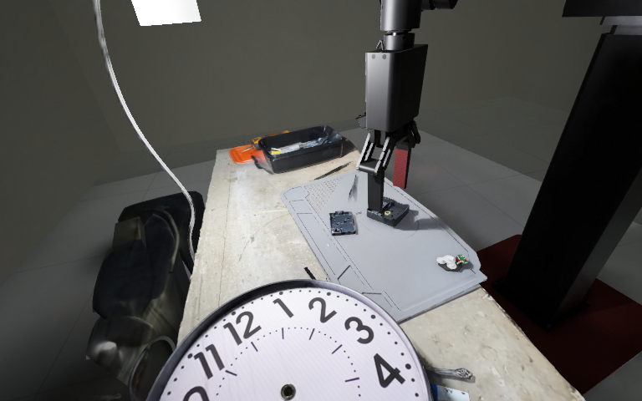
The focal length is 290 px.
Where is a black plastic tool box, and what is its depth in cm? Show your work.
Position in the image: (286, 139)
Edge pixels: (265, 157), (344, 137)
Apparent size = sqrt((344 - 265)^2 + (157 - 137)^2) = 81 px
Physical size: about 19.6 cm
Depth = focal length * physical size / apparent size = 290 * 19.6 / 81 = 70.2 cm
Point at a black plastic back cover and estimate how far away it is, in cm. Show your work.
Position in the image: (340, 226)
Edge pixels: (330, 224), (354, 221)
Apparent size = sqrt((354 - 330)^2 + (224 - 221)^2) = 24 px
Physical size: about 4.2 cm
Depth = focal length * physical size / apparent size = 290 * 4.2 / 24 = 50.8 cm
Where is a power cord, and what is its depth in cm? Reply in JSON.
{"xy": [99, 17], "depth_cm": 28.2}
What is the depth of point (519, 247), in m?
0.860
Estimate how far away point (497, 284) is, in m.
0.970
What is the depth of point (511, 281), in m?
0.919
